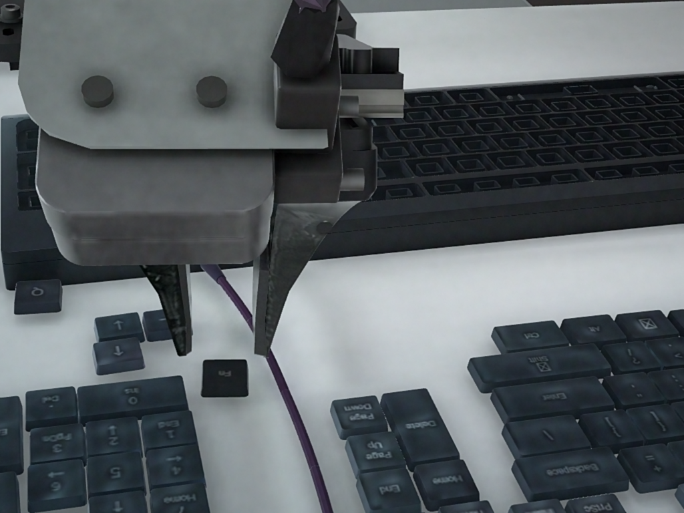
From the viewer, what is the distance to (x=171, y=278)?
0.312 meters

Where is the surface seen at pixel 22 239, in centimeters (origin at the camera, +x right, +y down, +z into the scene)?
(-11.9, -0.6, 41.0)

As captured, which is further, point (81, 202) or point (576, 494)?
point (576, 494)

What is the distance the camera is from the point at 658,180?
0.474 meters

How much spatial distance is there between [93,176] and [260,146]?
0.098 feet

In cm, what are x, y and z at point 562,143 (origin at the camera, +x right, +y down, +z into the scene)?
(10.2, -5.2, 50.8)

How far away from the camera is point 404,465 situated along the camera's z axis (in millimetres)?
332

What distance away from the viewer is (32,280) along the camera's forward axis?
0.409 m

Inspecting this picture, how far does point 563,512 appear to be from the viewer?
1.042ft

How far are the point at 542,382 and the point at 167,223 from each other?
20.5cm

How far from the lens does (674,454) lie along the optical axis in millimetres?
342

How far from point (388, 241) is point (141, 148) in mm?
255

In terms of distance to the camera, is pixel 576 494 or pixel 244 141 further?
pixel 576 494

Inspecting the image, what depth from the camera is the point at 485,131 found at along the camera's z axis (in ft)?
1.695

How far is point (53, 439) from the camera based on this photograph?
0.332 meters

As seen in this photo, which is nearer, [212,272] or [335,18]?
[335,18]

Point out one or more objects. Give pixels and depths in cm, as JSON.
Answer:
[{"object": "number pad keycap", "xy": [183, 428], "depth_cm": 34.0}]

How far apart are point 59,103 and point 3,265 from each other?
0.225 meters
